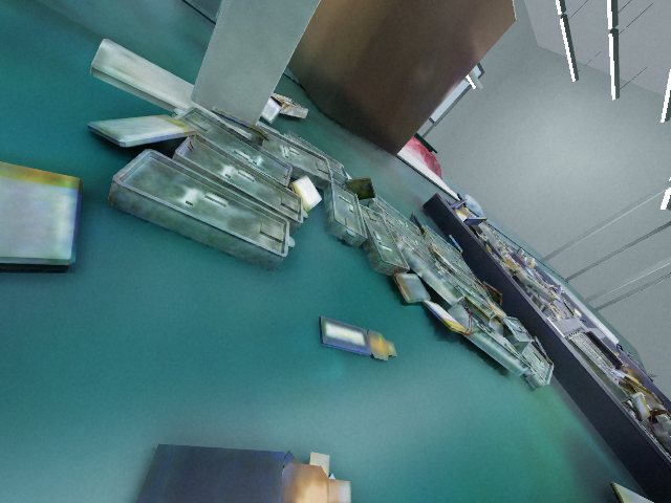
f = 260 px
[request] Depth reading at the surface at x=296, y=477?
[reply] The distance from the camera to the surface at x=296, y=477 is 6.1 cm.
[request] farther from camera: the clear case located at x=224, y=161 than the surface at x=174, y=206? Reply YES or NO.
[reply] YES
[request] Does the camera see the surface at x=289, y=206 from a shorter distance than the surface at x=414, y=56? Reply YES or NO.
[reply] YES
